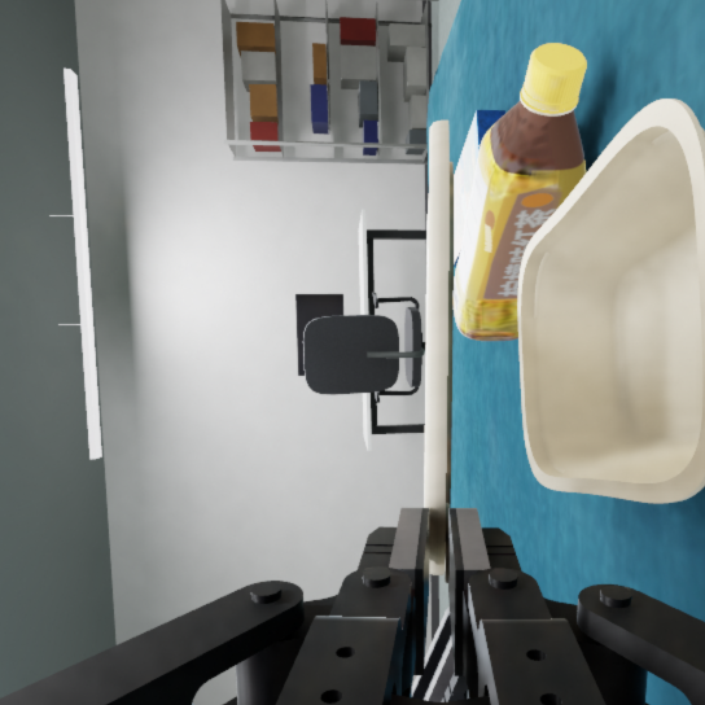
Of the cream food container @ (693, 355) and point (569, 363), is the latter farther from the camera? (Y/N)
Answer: Y
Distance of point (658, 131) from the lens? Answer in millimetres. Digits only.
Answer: 205
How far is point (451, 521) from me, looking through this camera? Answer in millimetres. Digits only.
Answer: 139
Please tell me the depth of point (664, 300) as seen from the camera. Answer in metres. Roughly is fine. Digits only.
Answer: 0.29
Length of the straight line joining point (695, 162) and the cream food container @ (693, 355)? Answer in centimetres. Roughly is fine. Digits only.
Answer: 11
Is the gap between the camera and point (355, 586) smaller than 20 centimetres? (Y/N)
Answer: Y
